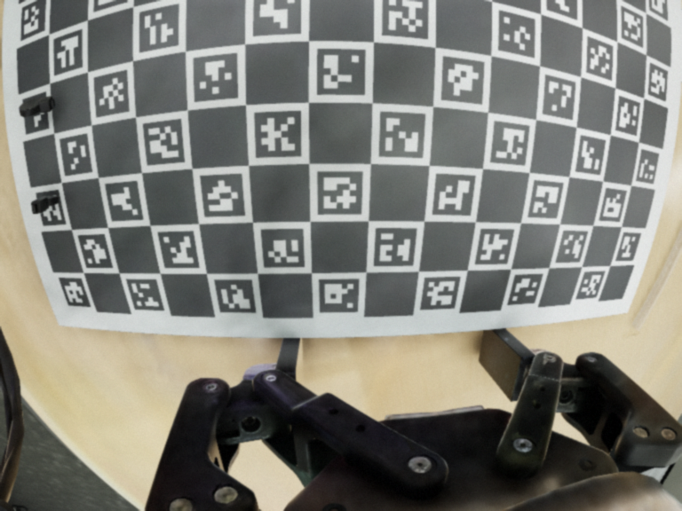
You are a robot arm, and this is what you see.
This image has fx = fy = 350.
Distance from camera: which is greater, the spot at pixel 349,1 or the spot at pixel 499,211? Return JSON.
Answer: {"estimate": "spot at pixel 499,211"}
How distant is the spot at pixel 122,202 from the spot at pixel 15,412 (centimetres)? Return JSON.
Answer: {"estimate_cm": 8.9}
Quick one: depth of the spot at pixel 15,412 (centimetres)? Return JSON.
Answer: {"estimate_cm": 7.6}
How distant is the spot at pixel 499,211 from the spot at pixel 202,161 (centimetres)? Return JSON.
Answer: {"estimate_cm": 10.7}
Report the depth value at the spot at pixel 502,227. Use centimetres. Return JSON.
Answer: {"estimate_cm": 12.4}
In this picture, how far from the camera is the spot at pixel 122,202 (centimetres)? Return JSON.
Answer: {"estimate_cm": 11.3}
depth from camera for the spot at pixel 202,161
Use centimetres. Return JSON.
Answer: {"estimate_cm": 10.9}
